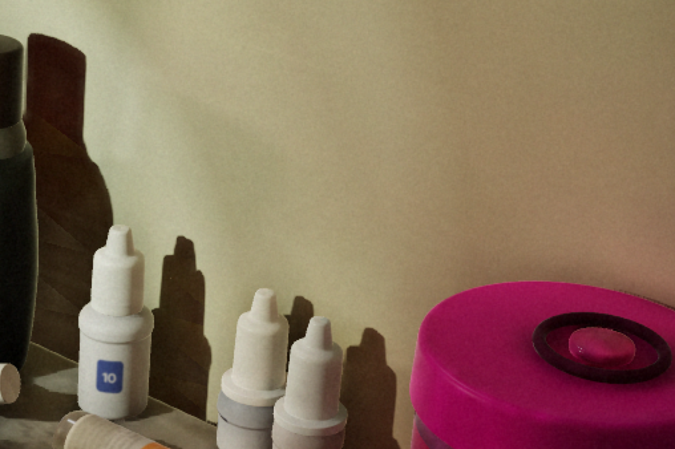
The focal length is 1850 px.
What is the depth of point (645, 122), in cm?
54.8
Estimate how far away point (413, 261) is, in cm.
61.2
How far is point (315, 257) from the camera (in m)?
0.64
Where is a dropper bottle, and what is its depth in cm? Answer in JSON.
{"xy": [108, 389], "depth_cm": 66.3}
